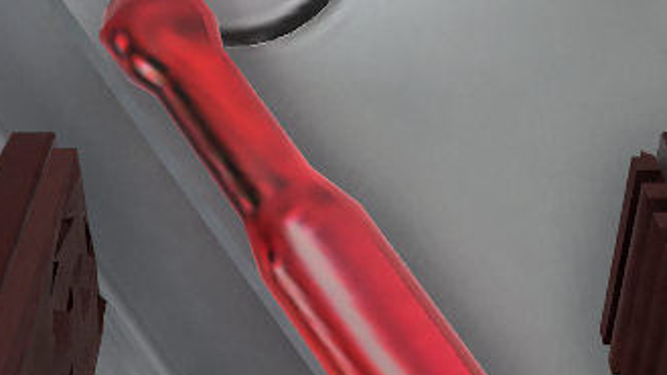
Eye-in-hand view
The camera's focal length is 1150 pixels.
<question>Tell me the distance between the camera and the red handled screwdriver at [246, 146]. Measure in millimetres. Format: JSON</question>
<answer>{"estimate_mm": 110}</answer>
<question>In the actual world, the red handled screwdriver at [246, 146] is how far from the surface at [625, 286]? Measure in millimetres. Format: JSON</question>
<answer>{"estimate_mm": 37}</answer>
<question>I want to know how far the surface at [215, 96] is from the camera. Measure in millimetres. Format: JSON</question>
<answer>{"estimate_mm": 110}</answer>
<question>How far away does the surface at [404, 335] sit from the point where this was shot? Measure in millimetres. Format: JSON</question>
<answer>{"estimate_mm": 106}</answer>
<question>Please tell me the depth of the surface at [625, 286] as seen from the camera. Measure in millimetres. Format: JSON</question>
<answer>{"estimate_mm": 100}</answer>
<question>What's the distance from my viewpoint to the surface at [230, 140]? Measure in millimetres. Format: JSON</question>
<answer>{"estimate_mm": 110}</answer>
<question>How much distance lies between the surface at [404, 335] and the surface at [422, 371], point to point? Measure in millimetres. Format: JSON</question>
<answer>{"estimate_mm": 4}</answer>
